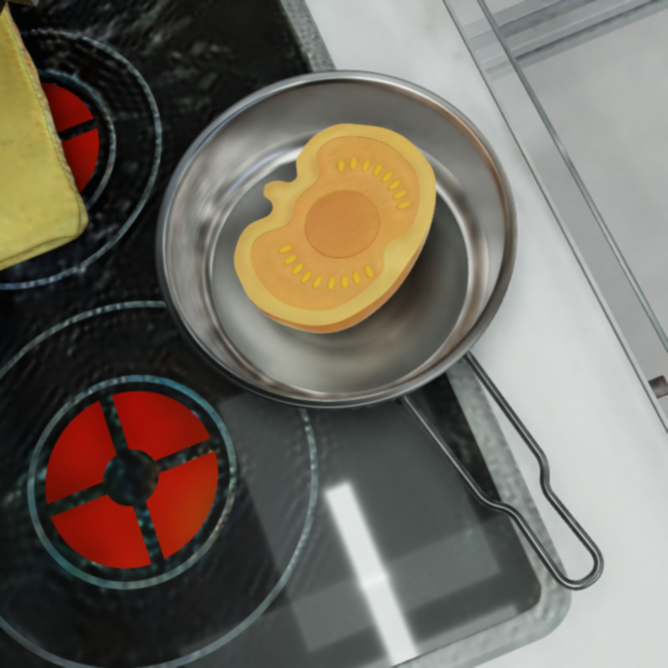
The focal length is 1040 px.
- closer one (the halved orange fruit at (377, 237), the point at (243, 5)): The halved orange fruit at (377, 237).
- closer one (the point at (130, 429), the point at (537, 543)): The point at (537, 543).
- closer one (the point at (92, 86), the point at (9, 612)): The point at (9, 612).
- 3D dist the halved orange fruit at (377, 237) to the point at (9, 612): 14.7 centimeters.
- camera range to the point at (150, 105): 33.2 centimeters.
